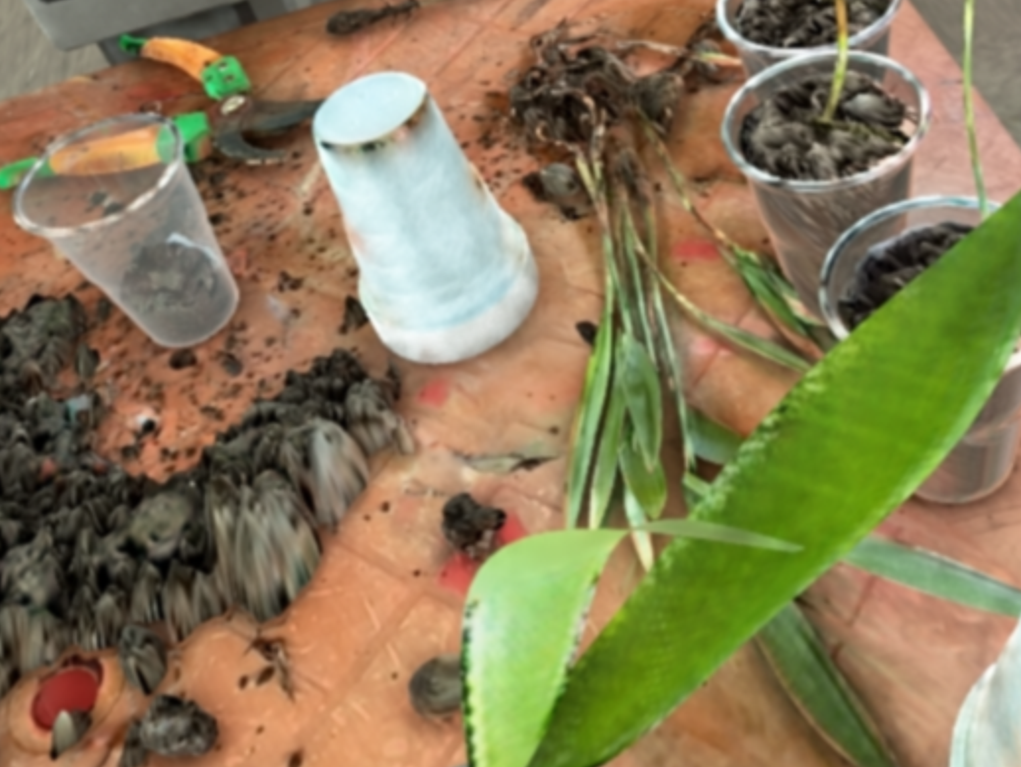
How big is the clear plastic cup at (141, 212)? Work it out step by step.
True size ≈ 10.1 cm
Edge pixels: (59, 141), (238, 295)
Size in pixels = √((238 - 59)² + (295 - 141)²) = 236 px
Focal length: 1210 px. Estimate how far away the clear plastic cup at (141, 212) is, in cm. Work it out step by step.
Distance from the camera = focal length · true size / size in pixels = 1210 · 10.1 / 236 = 51.8 cm
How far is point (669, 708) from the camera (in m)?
0.162
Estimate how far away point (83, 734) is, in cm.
41.9
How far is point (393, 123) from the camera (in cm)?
44.5
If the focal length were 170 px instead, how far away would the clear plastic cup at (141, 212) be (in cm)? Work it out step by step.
Distance from the camera = focal length · true size / size in pixels = 170 · 10.1 / 236 = 7.3 cm
